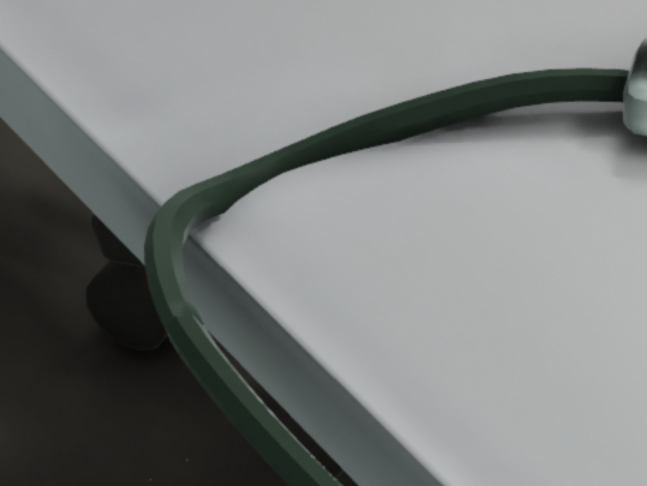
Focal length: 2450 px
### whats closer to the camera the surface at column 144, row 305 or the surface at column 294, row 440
The surface at column 294, row 440

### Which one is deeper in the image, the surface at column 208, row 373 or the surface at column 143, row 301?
The surface at column 143, row 301

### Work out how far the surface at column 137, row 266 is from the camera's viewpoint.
152 centimeters

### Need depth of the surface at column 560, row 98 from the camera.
43 centimeters

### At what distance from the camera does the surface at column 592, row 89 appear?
43 centimeters

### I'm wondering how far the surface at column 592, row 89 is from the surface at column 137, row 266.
110 centimeters

